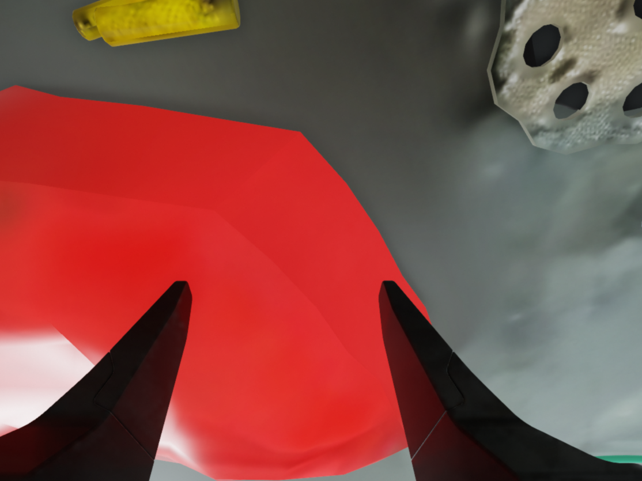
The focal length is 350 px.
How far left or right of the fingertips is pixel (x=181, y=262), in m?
Left: 0.04 metres.
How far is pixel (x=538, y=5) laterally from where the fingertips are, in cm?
Right: 10 centimetres.
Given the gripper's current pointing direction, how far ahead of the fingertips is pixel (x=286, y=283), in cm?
2 centimetres.
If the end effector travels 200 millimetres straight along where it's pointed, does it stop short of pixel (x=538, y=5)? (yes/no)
No.
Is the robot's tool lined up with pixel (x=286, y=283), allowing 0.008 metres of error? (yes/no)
No.
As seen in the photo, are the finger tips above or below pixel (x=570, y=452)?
Above.
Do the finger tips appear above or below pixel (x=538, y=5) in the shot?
Below.
